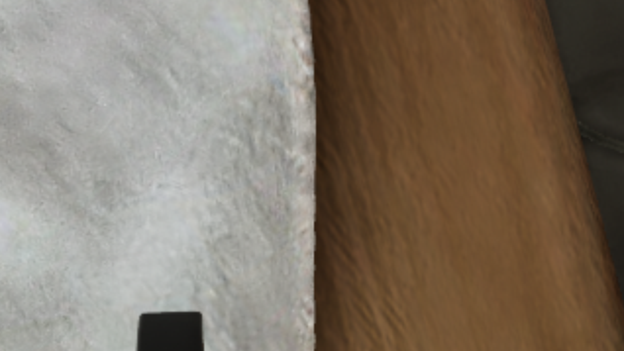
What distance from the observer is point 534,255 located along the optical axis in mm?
286

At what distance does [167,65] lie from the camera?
0.860 ft

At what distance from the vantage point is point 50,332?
270 mm

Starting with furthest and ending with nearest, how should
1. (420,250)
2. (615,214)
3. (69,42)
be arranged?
1. (615,214)
2. (420,250)
3. (69,42)

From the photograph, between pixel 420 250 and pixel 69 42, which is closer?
pixel 69 42

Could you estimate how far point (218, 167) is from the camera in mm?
260

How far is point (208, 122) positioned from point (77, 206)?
29mm

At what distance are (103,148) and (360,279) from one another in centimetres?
5.7

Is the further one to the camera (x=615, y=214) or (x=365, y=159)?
(x=615, y=214)

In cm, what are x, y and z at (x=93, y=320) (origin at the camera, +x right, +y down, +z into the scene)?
(-4.1, 2.7, 26.8)

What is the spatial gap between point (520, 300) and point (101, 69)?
94mm

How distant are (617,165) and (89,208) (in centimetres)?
72.2

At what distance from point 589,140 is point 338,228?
0.684 m

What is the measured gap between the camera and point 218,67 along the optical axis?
26.1 cm

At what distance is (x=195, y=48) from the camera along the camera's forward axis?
0.261 meters

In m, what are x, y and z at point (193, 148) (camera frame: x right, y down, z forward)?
(-0.021, -0.005, 0.262)

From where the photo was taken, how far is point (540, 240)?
285 millimetres

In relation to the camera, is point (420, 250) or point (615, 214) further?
point (615, 214)

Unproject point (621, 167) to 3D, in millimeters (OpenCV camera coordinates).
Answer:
(198, -5, 949)

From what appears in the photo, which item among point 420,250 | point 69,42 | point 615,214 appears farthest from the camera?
point 615,214

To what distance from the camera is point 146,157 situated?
0.868 feet

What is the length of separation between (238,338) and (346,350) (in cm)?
3.1

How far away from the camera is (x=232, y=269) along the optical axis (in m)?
0.262
